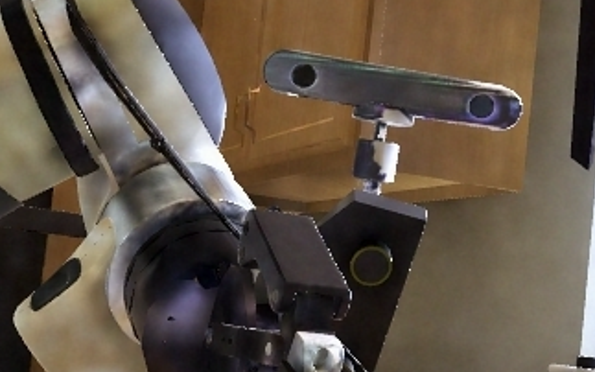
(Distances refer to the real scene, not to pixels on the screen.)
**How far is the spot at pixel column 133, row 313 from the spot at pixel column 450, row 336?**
~4.9 feet

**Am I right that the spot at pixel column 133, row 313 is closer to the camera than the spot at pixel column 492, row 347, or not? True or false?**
true

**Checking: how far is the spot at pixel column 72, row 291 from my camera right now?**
~1.7 feet

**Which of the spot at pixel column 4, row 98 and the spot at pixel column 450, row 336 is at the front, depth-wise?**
the spot at pixel column 4, row 98

